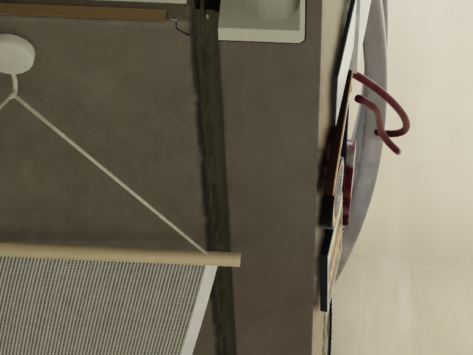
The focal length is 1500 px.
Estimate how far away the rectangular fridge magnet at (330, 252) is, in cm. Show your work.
Real size ≈ 9.0 cm
Opposite edges: (320, 302), (342, 200)
Apparent size = √((342 − 320)² + (302 − 200)²) = 104 px
Distance from the camera = focal length × real size / apparent size = 1500 × 9.0 / 104 = 129.8 cm
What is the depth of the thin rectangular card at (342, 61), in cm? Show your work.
Real size ≈ 8.9 cm
Opposite edges: (331, 116), (356, 2)
Apparent size = √((356 − 331)² + (116 − 2)²) = 117 px
Distance from the camera = focal length × real size / apparent size = 1500 × 8.9 / 117 = 114.1 cm
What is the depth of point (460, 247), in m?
2.960
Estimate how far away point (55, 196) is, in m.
1.125
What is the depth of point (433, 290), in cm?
290.2
